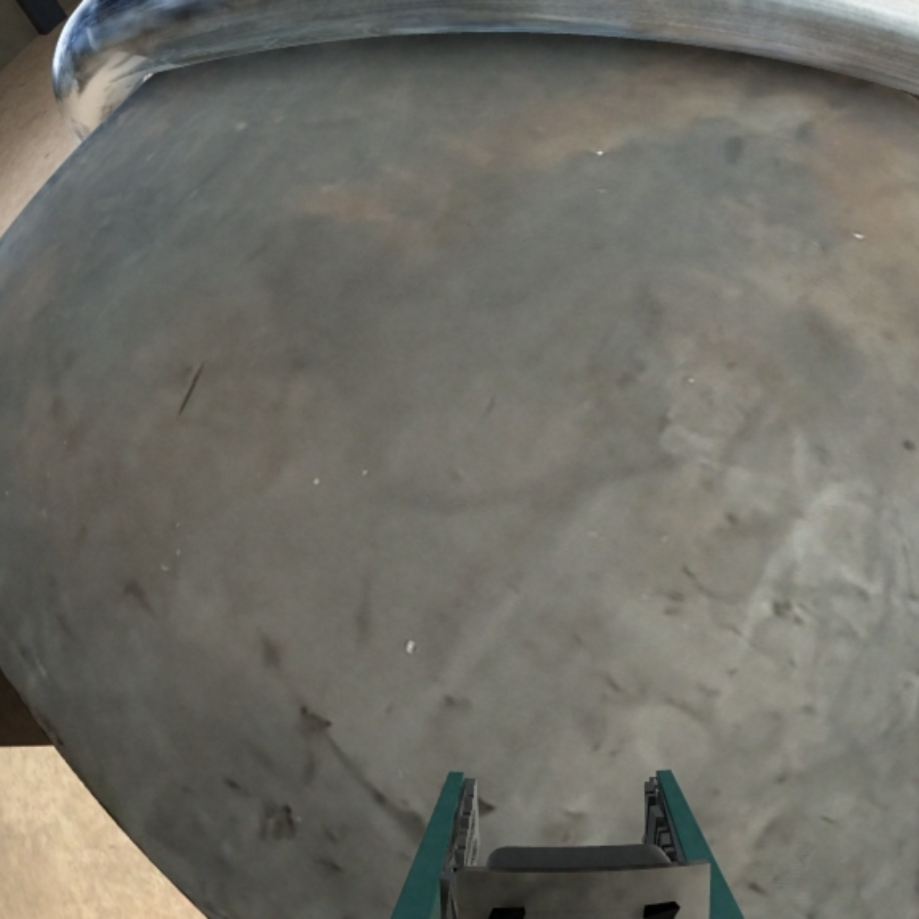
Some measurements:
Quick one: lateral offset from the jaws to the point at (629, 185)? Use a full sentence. The sideways correction needed to align the end effector with the point at (629, 185) is 39 millimetres to the right.
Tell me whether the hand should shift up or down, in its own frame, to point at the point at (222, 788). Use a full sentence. For pointing at the point at (222, 788), the required vertical shift in the gripper's own frame is down.
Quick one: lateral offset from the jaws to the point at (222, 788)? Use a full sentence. The sideways correction needed to align the end effector with the point at (222, 788) is 137 millimetres to the left.
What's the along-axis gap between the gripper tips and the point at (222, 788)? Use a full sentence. The along-axis distance from the fingertips to the point at (222, 788) works out to 57 millimetres.
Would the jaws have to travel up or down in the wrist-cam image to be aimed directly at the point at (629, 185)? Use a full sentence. In my own camera frame, to point at the point at (629, 185) I have to go up.
